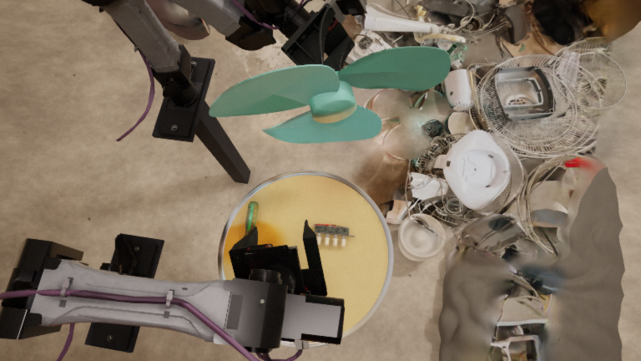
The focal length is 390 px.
How far off is the spot at pixel (175,317) from the teal fan blade seen at (334,114) in metres? Reply in plain English.
In the real scene, the teal fan blade seen at (334,114) and the spot at pixel (175,317) are separated by 0.38 m, point to point.
Compute the depth of the teal fan blade seen at (334,114) in camera coordinates. (Unit: metres) Reply in plain English.
From where the picture was taken, the teal fan blade seen at (334,114) is about 0.62 m away.
Depth estimate for the spot at pixel (416,193), please. (Unit: metres) Reply in plain English.
The spot at pixel (416,193) is at a depth of 1.33 m.
